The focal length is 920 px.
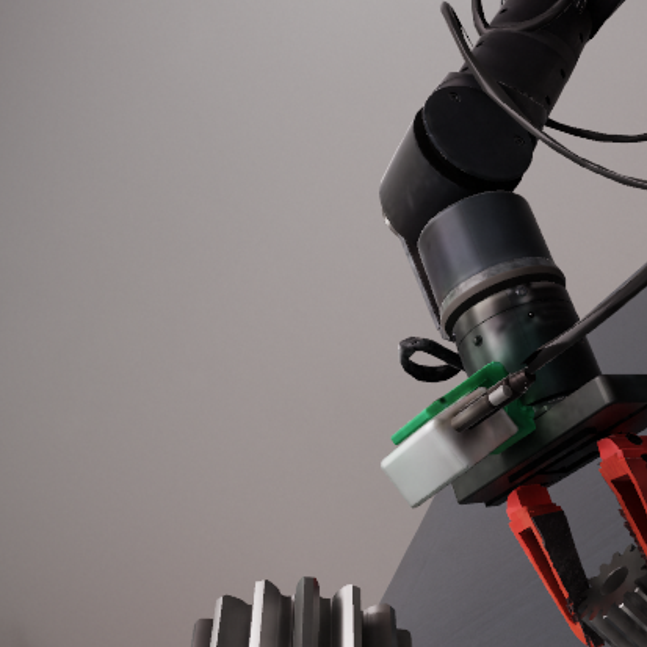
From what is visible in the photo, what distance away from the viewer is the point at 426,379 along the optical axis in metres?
0.468

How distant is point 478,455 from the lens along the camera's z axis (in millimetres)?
352

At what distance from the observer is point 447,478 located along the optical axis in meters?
0.354

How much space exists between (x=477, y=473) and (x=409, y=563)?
0.684 metres

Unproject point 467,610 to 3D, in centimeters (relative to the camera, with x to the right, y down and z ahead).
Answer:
(12.4, 24.7, 78.6)

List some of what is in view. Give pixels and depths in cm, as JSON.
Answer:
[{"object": "silver gear", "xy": [610, 608], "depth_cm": 36.4}]

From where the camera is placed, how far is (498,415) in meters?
0.370

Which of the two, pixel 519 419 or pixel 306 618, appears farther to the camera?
pixel 519 419

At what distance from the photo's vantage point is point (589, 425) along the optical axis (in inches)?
14.76

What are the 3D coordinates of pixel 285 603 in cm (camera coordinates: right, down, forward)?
(-0.7, 5.1, 16.5)

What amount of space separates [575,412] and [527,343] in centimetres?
4.4

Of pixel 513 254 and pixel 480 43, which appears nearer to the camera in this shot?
pixel 513 254

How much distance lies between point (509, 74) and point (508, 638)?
15.76 inches

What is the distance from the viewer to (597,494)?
2.435 feet

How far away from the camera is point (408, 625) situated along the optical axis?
89.2cm

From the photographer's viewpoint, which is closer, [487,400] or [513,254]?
[487,400]

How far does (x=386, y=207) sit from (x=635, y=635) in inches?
9.53

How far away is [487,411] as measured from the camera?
34.1 cm
